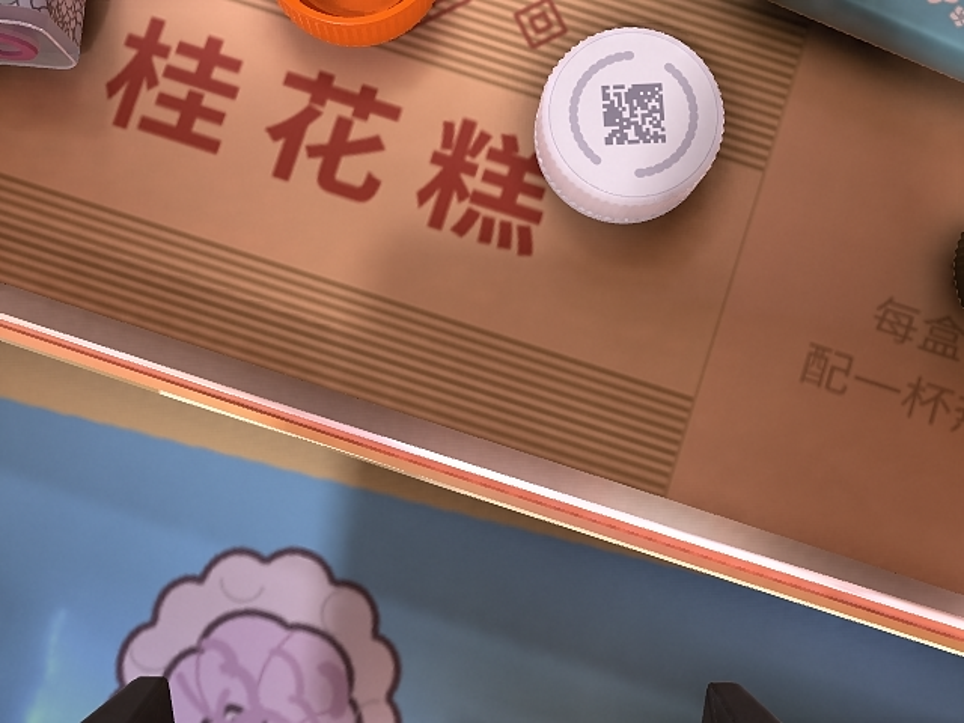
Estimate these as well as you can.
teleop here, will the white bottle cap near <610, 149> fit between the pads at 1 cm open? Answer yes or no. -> No
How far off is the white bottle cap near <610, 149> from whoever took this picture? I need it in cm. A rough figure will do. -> It's 17 cm away.
